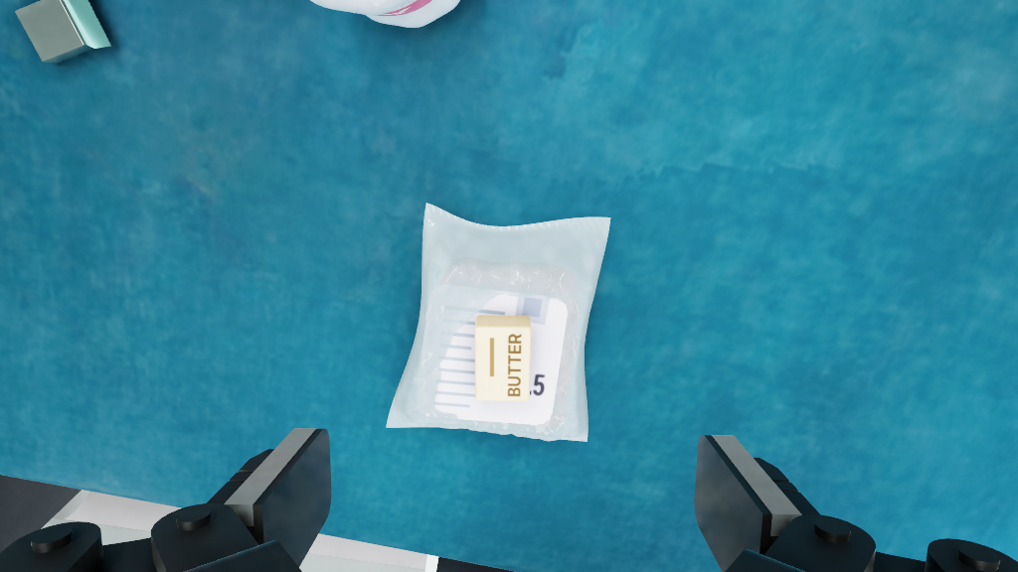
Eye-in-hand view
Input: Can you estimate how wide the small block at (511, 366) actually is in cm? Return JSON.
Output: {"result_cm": 2.6}
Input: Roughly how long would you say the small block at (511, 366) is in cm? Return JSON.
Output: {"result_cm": 4.1}
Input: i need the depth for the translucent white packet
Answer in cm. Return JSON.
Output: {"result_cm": 28.8}
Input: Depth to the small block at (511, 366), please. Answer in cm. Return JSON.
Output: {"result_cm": 28.7}
